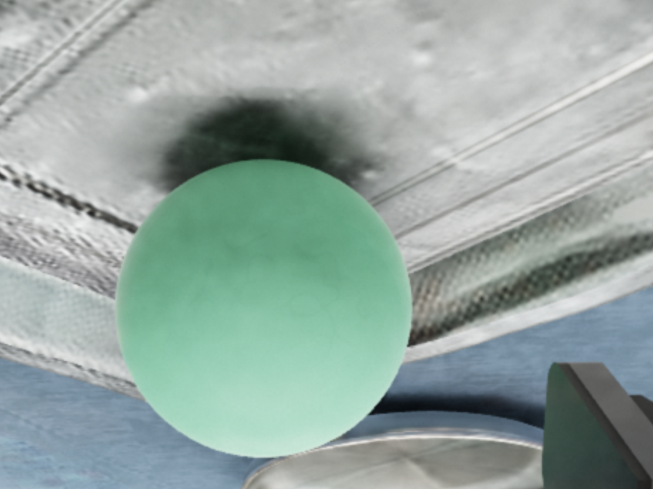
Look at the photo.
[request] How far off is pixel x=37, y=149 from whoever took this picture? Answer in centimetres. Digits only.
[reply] 21.5
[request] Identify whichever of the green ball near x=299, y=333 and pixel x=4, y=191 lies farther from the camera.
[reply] pixel x=4, y=191
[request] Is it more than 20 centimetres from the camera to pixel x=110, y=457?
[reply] yes
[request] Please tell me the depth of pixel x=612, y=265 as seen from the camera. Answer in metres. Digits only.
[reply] 0.236
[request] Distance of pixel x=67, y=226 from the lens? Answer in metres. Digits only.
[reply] 0.242
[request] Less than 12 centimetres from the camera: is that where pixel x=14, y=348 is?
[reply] no
